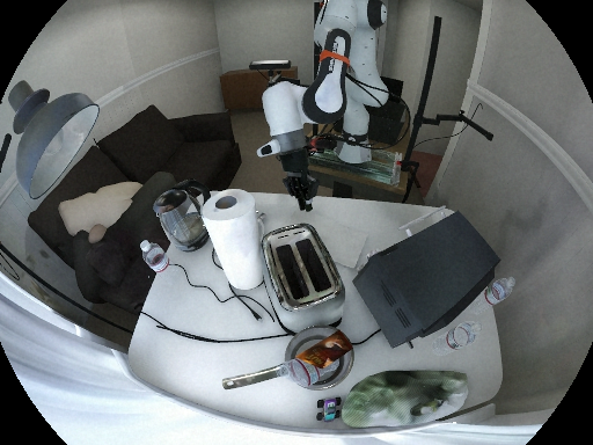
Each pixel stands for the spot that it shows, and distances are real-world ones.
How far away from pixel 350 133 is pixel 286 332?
78.5 centimetres

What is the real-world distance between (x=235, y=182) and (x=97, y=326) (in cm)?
187.9

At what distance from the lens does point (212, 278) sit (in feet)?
2.12

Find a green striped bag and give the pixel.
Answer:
[418,408]

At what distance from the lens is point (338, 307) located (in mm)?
455

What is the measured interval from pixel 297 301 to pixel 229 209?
0.23 meters

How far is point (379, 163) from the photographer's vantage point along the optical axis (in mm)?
976

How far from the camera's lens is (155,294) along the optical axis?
59.9 centimetres

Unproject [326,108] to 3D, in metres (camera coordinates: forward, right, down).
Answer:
(0.412, 0.061, -0.237)

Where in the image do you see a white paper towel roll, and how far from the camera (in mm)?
(228, 232), 434 mm

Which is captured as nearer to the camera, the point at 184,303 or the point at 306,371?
the point at 306,371

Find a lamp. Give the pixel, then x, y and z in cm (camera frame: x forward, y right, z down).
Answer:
[73, 121], at (24.9, -46.0, -20.9)

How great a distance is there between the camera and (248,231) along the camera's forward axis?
46.3 cm

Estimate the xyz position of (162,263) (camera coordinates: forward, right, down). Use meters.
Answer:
(0.541, -0.382, 0.117)

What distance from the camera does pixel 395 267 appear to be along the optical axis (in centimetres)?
43.6

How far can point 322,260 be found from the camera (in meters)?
0.48

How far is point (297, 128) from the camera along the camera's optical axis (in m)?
0.50

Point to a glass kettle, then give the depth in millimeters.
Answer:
(176, 201), 578 millimeters

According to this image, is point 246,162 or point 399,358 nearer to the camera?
point 399,358

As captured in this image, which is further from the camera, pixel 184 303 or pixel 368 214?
pixel 368 214

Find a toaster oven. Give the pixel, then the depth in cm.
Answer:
(399,282), 41.2 cm

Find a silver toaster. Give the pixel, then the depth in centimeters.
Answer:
[306,274], 46.0 centimeters

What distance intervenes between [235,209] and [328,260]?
0.23 meters
